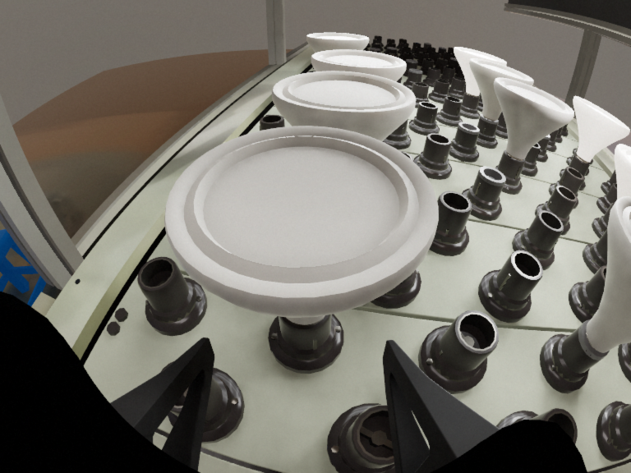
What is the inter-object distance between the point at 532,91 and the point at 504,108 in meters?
0.085

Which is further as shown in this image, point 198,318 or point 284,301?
point 198,318

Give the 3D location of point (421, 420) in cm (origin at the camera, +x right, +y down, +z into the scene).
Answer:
(3.3, 5.8, 8.0)

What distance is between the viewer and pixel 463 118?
588 millimetres

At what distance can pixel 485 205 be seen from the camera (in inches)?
13.25

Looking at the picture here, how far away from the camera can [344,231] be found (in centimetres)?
11.8

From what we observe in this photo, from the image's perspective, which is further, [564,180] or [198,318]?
[564,180]

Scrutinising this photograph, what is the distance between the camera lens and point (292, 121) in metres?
0.218

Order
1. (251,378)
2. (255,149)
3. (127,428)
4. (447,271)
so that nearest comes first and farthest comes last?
(127,428), (255,149), (251,378), (447,271)

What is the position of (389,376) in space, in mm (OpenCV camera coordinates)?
(32, 60, 120)

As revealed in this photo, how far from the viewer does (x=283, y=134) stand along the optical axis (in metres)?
0.169

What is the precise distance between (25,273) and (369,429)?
1.587 metres

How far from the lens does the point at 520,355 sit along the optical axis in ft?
0.704

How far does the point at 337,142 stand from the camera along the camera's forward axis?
163mm

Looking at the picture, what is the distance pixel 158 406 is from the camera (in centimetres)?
7.8

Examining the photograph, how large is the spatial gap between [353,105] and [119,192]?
1.088 ft

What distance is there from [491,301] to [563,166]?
45.8 centimetres

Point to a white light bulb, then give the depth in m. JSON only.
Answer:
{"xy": [610, 130], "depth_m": 0.299}
